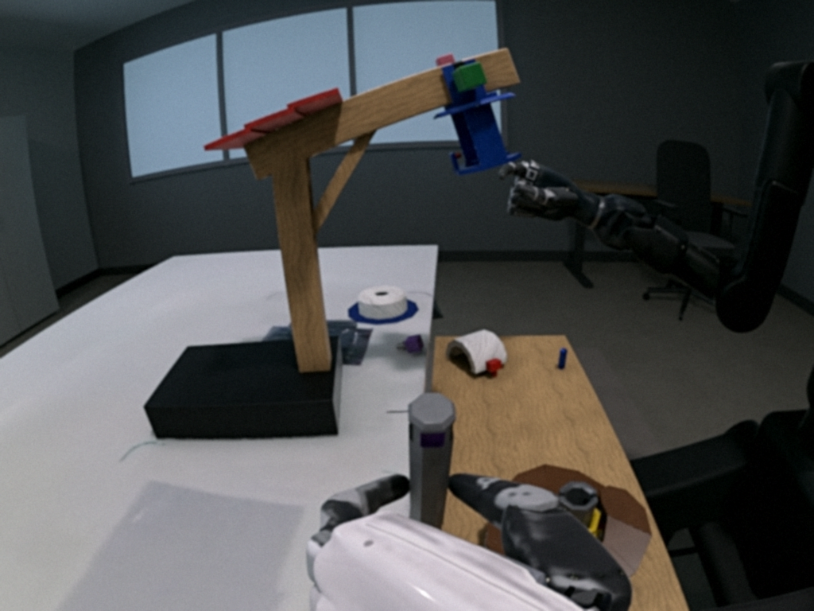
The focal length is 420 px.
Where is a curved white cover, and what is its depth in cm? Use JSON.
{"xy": [483, 351], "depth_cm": 61.2}
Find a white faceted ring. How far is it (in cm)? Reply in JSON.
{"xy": [371, 304], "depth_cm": 60.0}
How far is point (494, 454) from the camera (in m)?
0.455
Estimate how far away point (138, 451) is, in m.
0.332
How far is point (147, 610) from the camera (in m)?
0.183
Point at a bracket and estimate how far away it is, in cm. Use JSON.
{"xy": [472, 132], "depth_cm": 31.4}
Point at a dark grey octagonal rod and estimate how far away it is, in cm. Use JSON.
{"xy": [439, 431], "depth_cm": 14.8}
